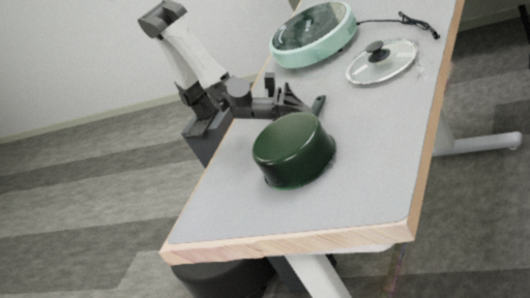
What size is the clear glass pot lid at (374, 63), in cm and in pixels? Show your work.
Actual size ≈ 19.4 cm
Opposite edges: (346, 78), (415, 44)
Size in the image = √((415 - 346)² + (78 - 44)²) = 77 px
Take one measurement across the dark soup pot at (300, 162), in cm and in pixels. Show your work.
Actual size ≈ 17.1 cm
Opposite edges: (260, 169), (327, 132)
Size in the image = √((327 - 260)² + (169 - 132)²) = 77 px
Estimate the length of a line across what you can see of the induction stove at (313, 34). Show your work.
Actual size ≈ 26.1 cm
Opposite edges: (271, 54), (353, 16)
Size in the image = √((353 - 271)² + (54 - 16)²) = 90 px
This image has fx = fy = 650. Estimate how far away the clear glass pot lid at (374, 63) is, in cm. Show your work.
Distance = focal length × actual size / size in the image = 650 × 19.4 / 77 = 163.8 cm
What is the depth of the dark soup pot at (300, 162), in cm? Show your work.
Distance = focal length × actual size / size in the image = 650 × 17.1 / 77 = 144.4 cm
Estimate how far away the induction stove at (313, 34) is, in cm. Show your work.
Distance = focal length × actual size / size in the image = 650 × 26.1 / 90 = 188.5 cm
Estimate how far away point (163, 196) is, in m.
3.298
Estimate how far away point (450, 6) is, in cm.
177.3
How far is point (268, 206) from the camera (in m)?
1.470
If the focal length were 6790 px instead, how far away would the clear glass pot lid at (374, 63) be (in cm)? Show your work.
Distance = focal length × actual size / size in the image = 6790 × 19.4 / 77 = 1710.7 cm
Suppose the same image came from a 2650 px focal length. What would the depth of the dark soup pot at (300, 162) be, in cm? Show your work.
Distance = focal length × actual size / size in the image = 2650 × 17.1 / 77 = 588.5 cm
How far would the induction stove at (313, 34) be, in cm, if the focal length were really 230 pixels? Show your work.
Distance = focal length × actual size / size in the image = 230 × 26.1 / 90 = 66.7 cm
